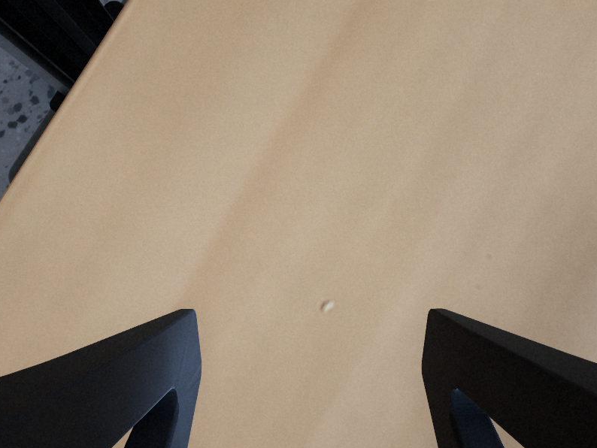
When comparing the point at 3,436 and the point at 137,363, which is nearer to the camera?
the point at 3,436

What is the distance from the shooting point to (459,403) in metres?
0.064

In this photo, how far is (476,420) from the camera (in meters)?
0.063

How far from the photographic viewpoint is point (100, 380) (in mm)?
42

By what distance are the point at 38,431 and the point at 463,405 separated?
57 mm

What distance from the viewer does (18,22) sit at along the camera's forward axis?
391 millimetres

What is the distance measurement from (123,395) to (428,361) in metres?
0.052

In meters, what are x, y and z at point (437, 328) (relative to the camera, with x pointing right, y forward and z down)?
(0.024, 0.070, 0.018)

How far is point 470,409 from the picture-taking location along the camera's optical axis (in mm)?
64

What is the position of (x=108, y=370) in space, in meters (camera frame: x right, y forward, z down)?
(-0.020, 0.043, 0.015)

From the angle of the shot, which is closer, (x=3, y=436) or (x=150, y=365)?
(x=3, y=436)

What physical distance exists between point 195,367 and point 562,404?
5.8 cm

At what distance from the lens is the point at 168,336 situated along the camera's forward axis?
0.060 meters

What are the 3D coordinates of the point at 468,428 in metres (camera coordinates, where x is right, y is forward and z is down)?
(0.026, 0.062, 0.031)

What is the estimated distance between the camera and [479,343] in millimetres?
54

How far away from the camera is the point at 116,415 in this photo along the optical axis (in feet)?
0.148

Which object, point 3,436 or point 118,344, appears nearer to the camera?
point 3,436

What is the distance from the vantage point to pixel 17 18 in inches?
15.29

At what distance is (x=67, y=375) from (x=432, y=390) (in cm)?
5.8

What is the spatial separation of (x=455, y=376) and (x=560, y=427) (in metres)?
0.024
